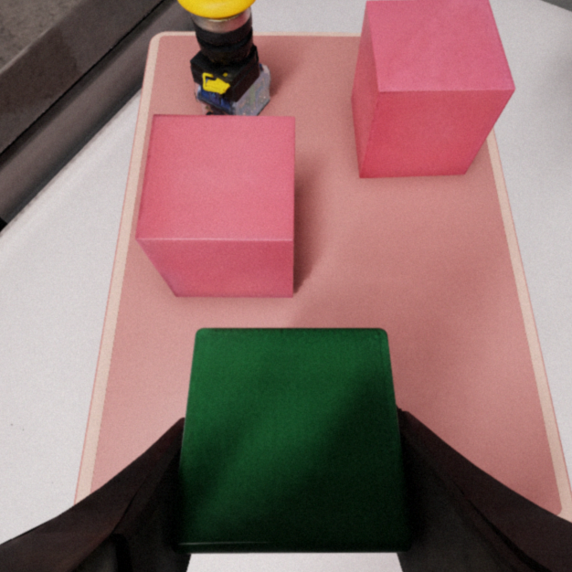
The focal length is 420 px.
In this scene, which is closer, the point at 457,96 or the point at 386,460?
the point at 386,460

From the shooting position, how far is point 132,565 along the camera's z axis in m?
0.063

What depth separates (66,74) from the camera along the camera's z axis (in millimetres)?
324

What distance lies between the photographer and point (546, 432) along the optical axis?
18.3 cm

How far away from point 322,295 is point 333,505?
0.133 meters

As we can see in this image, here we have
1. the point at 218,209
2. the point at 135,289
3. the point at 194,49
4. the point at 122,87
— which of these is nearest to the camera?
the point at 218,209

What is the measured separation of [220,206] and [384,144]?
9.9 centimetres

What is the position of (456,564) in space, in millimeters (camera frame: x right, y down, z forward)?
(28, 45, 65)

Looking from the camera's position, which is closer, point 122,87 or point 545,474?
point 545,474

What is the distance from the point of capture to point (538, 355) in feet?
0.647

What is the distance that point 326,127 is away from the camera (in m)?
0.252

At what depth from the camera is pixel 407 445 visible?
90 mm

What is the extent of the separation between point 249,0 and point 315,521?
205 mm

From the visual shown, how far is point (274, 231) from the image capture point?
0.157 m

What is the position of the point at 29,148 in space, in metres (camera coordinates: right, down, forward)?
(-0.207, -0.111, 0.350)

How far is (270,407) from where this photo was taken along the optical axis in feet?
0.306

